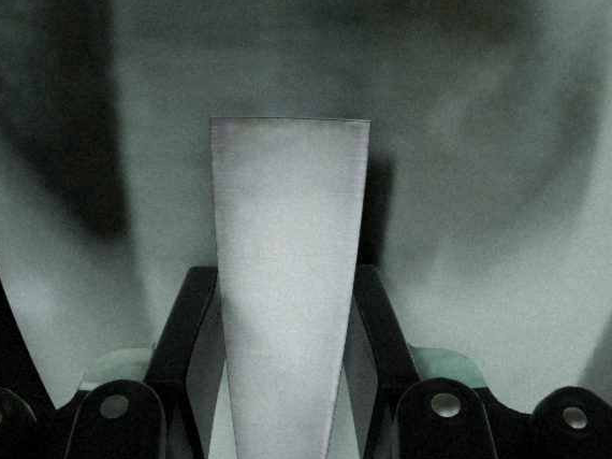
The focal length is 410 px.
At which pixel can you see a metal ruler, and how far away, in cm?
(265,167), 6.8 cm

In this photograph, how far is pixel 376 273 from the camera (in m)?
0.084

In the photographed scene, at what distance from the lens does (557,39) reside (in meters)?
0.070

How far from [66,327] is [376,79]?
9.8 centimetres

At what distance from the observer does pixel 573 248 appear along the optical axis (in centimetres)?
9.1

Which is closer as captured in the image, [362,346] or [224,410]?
[362,346]

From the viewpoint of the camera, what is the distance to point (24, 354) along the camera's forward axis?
99mm

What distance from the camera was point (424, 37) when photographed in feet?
0.232

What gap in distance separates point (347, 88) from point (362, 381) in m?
0.053

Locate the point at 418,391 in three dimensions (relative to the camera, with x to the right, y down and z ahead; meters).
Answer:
(0.015, 0.021, 0.050)

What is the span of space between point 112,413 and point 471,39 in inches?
3.41

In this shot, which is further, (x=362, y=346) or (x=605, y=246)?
(x=605, y=246)

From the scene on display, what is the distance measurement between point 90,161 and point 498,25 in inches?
3.47

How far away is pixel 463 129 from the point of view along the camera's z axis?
0.078 metres

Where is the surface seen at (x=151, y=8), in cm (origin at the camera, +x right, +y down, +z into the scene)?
(-2.8, -4.2, 6.7)

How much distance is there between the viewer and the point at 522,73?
0.240 ft

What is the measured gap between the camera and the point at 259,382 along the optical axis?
9.0 centimetres

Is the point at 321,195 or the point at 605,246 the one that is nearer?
the point at 321,195
